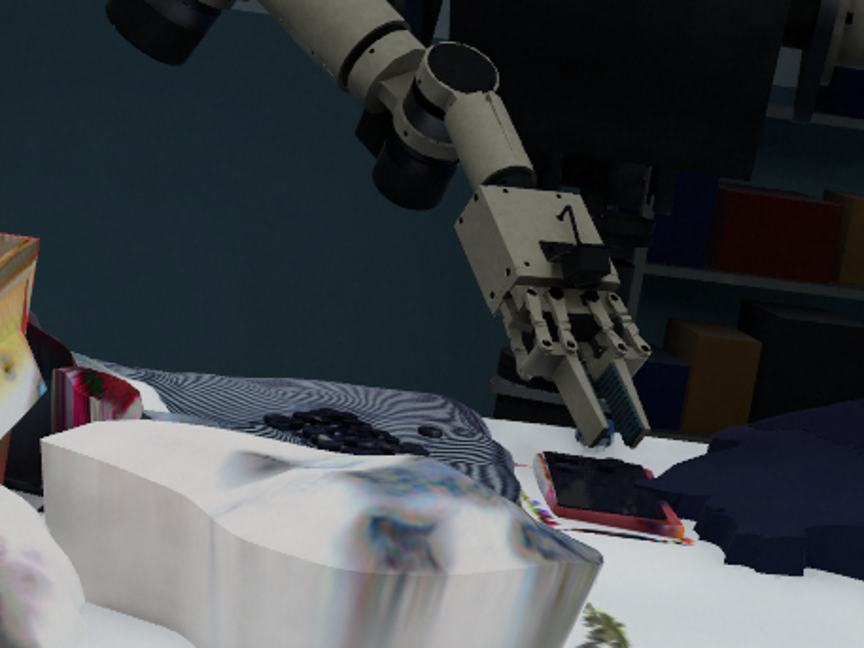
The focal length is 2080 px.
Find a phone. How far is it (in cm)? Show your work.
Position in the image: (556, 488)
Opposite edges: (537, 480), (667, 503)
Span in pixels = √((667 - 537)² + (503 - 480)²) = 132 px
True span ≈ 7.8 cm
Depth = focal length × true span / span in pixels = 2080 × 7.8 / 132 = 122.9 cm
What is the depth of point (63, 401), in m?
1.032
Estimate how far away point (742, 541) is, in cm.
113.7
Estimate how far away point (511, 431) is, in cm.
142.7
